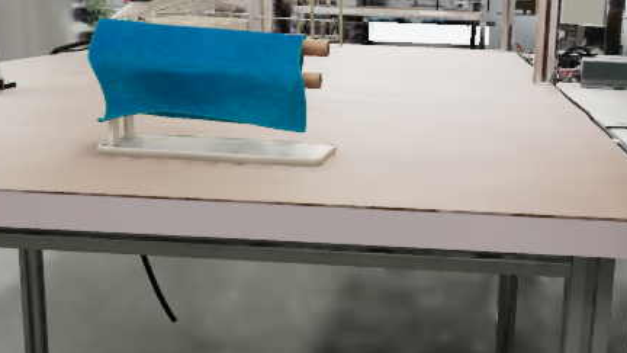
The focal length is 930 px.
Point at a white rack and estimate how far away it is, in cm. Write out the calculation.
Position in the image: (145, 150)
Edge pixels: (109, 134), (336, 148)
Size in the image = sqrt((336 - 109)^2 + (148 - 134)^2) = 227 px
Physical size: about 24.0 cm
Distance = focal length * physical size / size in the image = 930 * 24.0 / 227 = 98.3 cm
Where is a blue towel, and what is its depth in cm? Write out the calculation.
Position in the image: (246, 80)
Edge pixels: (93, 69), (303, 80)
Size in the image = sqrt((303 - 93)^2 + (80 - 69)^2) = 210 px
Physical size: about 21.8 cm
Distance = focal length * physical size / size in the image = 930 * 21.8 / 210 = 96.5 cm
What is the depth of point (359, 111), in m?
1.398
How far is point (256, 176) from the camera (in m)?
0.886
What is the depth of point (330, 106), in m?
1.435
